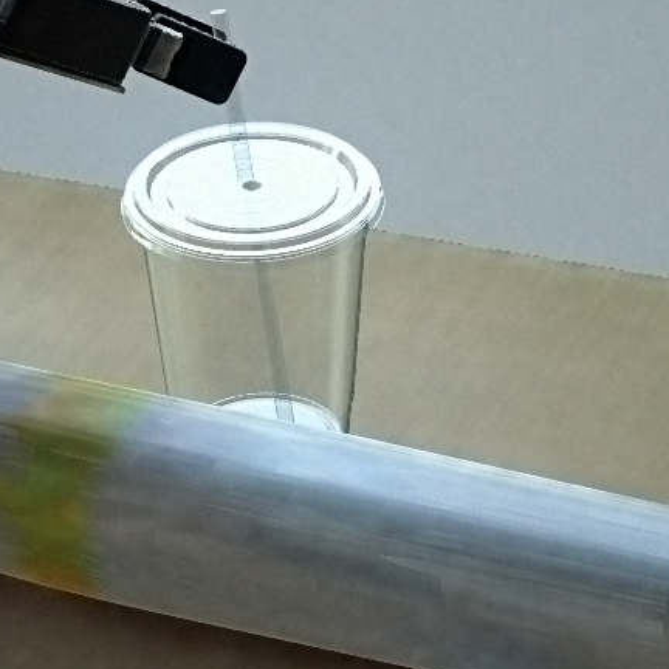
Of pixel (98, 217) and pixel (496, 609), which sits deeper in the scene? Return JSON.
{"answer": "pixel (98, 217)"}
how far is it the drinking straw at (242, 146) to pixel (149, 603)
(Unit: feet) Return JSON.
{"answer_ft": 0.6}
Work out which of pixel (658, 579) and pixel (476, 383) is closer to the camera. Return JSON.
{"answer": "pixel (658, 579)"}
